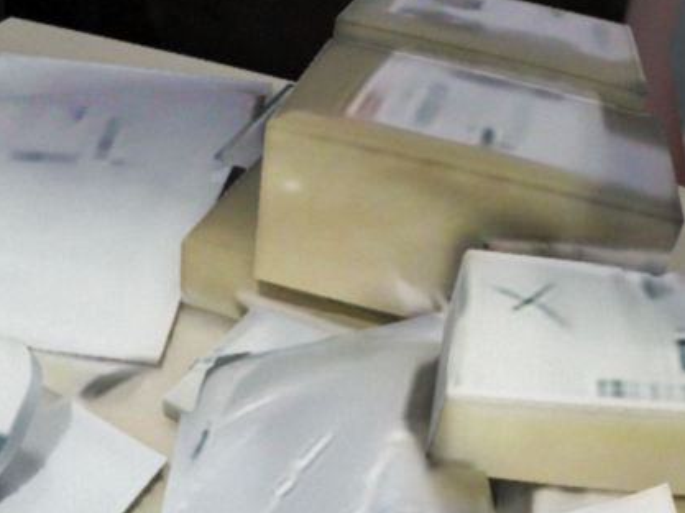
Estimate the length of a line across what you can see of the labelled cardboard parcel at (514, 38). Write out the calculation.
Physical size ≈ 14.9 cm
Endpoints: (353, 0), (643, 70)
Size in the image = √((643 − 353)² + (70 − 0)²) = 298 px
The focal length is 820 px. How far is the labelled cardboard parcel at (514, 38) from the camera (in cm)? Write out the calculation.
Distance = focal length × physical size ÷ size in the image = 820 × 14.9 ÷ 298 = 41.0 cm
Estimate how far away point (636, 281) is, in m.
0.280
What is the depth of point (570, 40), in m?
0.395
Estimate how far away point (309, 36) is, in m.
2.007
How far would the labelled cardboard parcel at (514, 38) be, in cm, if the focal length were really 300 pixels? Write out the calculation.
Distance = focal length × physical size ÷ size in the image = 300 × 14.9 ÷ 298 = 15.0 cm
